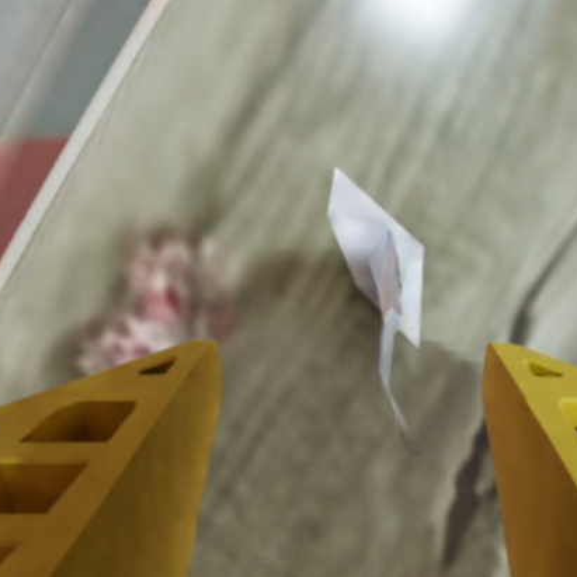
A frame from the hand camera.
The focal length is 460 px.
Between the spot at 111,298 and the spot at 556,205, the greater distance from the camera belongs to the spot at 111,298.
Between the spot at 66,541 and the spot at 114,69, the nearer to the camera turns out to be the spot at 66,541.
The picture puts the paper crane at 364,246 at a depth of 14 centimetres.
Relative to the camera, the spot at 552,329 sits at a depth of 14 centimetres.
Measured from the camera, the spot at 211,562 is 18 centimetres away.
